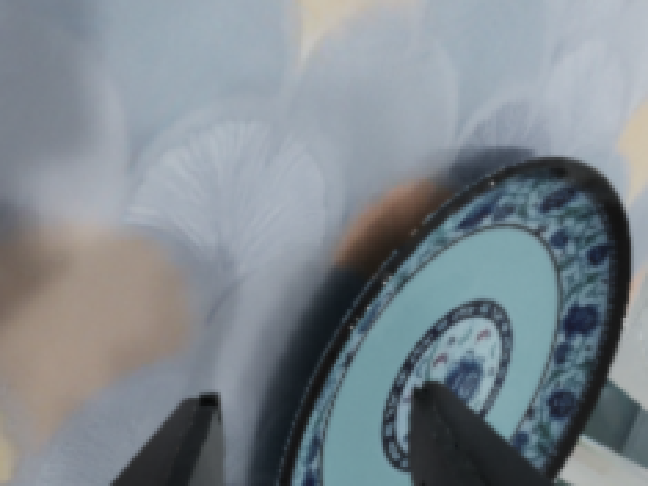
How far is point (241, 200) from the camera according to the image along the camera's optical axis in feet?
0.51

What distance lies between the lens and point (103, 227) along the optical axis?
0.14m

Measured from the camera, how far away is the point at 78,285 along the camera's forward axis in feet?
0.45

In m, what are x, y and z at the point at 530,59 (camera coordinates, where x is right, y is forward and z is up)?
(0.065, 0.211, 0.059)

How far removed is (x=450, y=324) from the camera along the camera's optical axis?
8.92 inches

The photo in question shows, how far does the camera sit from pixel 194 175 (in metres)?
0.14

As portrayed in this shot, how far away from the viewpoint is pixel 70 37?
0.12 metres

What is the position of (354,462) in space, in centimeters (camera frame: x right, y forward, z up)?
(0.9, 21.8, -7.2)

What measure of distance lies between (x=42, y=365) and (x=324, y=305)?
7.9 cm

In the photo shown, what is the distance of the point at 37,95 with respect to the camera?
11.8cm

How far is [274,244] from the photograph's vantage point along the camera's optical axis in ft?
0.55

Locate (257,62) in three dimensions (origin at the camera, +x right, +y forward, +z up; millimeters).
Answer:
(-15, 146, 41)

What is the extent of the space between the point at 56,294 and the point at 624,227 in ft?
0.67

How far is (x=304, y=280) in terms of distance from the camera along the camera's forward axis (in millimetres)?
180
